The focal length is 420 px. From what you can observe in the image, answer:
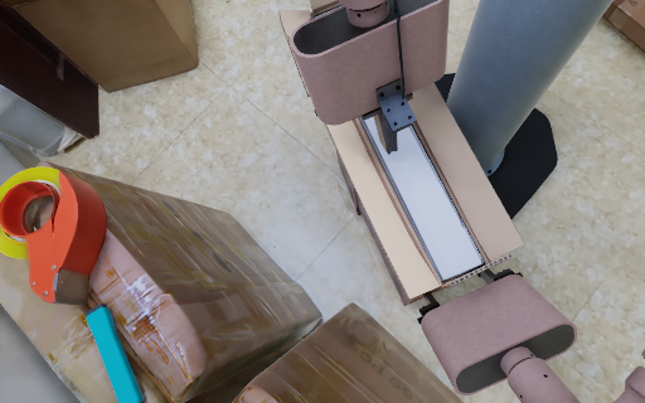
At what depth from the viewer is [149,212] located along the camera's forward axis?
31.03 inches

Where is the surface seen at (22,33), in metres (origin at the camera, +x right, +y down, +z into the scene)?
(-0.802, -0.449, 1.128)

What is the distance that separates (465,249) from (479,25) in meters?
0.388

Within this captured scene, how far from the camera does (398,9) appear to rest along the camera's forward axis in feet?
1.198

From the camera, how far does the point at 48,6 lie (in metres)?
1.069

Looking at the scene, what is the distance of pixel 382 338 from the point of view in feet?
3.402

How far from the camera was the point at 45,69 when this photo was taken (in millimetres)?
1196

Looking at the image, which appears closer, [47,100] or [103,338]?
[103,338]

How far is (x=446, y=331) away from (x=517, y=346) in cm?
7.8

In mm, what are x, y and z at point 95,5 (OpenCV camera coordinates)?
(-588, -507, 1094)

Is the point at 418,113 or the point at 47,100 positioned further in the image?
the point at 47,100

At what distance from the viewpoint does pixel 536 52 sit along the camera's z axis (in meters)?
0.643

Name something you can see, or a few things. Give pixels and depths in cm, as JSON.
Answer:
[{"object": "orange tape dispenser", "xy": [54, 248], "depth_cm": 53.8}, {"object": "brown taped box", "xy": [199, 315], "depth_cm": 59.8}, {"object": "blue utility knife", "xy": [111, 360], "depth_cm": 53.6}]

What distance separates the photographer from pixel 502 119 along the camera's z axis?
84.9 cm

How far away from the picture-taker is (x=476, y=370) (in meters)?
0.470

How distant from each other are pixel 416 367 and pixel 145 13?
1162mm

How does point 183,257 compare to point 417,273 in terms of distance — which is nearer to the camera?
point 417,273

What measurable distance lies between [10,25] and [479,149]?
122.4 cm
